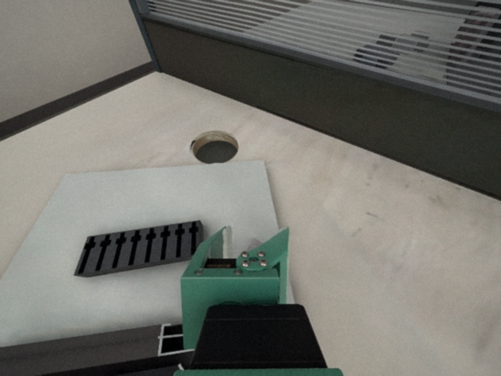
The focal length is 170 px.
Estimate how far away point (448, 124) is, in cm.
22.6
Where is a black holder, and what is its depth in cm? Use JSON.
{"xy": [163, 244], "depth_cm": 17.8}
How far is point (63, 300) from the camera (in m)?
0.162
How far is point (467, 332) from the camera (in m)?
0.166
